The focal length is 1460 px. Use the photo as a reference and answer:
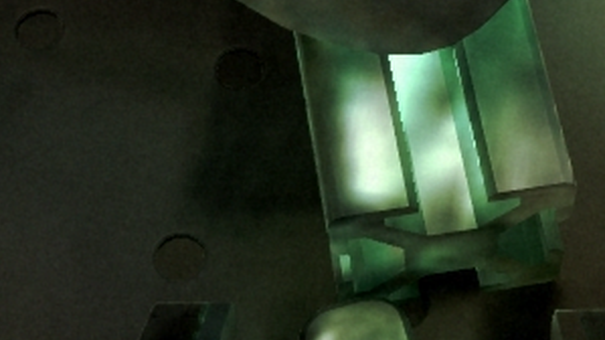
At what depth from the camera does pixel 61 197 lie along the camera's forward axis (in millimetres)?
171

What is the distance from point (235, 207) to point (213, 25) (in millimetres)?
25

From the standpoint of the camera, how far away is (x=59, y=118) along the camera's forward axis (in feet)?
0.579

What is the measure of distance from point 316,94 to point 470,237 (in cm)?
2.2

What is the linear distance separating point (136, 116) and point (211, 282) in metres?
0.024

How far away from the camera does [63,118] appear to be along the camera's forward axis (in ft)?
0.578

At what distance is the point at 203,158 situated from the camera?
0.173 m

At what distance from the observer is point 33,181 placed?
0.567ft

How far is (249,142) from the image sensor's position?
173 millimetres

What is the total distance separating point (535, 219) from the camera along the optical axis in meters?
0.160

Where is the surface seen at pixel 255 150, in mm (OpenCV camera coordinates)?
(-5, -2, 173)

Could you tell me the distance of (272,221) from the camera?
16.8cm

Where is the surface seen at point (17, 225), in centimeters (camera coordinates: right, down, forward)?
(-3.3, 0.6, 17.0)
